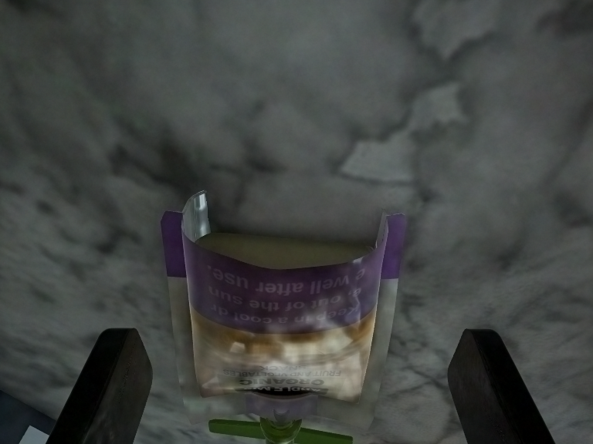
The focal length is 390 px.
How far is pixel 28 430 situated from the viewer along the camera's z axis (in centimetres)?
20.3

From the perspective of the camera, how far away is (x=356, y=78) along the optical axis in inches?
3.41

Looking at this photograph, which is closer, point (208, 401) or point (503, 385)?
point (503, 385)

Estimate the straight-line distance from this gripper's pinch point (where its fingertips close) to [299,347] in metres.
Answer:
0.01

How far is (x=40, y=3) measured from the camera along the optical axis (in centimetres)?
8.3

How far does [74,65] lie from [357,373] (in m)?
0.13

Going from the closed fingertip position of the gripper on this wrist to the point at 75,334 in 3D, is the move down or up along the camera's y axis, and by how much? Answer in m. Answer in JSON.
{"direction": "down", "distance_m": 0.021}

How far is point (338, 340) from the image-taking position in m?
0.11

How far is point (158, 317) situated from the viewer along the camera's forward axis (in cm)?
14.9

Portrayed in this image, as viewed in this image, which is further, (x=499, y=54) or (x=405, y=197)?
(x=405, y=197)

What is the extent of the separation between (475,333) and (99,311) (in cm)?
13.1

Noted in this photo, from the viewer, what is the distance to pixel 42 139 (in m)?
0.10

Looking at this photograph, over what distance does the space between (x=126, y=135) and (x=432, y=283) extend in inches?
3.88

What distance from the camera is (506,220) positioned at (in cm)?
10.6

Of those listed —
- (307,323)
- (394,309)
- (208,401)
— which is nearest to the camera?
(307,323)

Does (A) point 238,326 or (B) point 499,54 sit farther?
(A) point 238,326

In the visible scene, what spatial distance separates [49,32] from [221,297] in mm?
72

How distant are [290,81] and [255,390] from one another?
4.92 inches

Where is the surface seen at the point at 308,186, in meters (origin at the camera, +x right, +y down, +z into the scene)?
(0.003, -0.009, 0.106)

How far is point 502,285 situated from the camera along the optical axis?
12.2 cm

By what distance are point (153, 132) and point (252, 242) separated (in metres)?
0.04

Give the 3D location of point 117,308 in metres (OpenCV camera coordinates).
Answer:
(-0.067, 0.033, 0.148)

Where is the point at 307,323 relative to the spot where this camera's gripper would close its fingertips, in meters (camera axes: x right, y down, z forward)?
(0.002, 0.002, 0.000)

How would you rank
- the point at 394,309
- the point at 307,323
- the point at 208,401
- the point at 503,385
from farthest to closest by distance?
the point at 208,401
the point at 394,309
the point at 307,323
the point at 503,385

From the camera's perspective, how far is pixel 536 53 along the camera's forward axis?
0.08 m

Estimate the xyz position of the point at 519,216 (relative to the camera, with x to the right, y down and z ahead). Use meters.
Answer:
(0.059, -0.002, 0.105)

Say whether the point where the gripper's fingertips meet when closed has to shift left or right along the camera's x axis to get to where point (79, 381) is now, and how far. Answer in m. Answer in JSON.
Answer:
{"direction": "left", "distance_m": 0.043}
